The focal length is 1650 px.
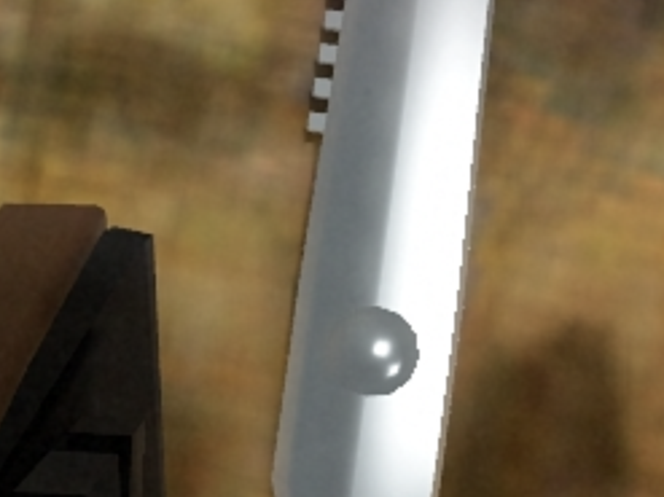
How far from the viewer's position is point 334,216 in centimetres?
9.1

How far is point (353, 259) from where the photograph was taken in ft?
0.30

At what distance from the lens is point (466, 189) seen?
91 millimetres

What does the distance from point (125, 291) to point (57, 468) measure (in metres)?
0.01

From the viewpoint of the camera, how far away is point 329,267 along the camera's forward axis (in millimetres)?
91

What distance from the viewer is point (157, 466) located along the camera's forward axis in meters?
0.07

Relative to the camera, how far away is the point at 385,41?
0.302 feet

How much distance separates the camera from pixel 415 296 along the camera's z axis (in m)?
0.09

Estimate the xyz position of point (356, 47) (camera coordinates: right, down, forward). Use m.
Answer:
(0.001, -0.011, 0.092)

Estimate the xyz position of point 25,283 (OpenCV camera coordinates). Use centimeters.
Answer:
(-1.1, 0.1, 5.7)

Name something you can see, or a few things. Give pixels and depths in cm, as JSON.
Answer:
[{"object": "silver thinning shears", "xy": [364, 390], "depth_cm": 9.0}]

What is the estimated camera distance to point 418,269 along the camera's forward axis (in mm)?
91
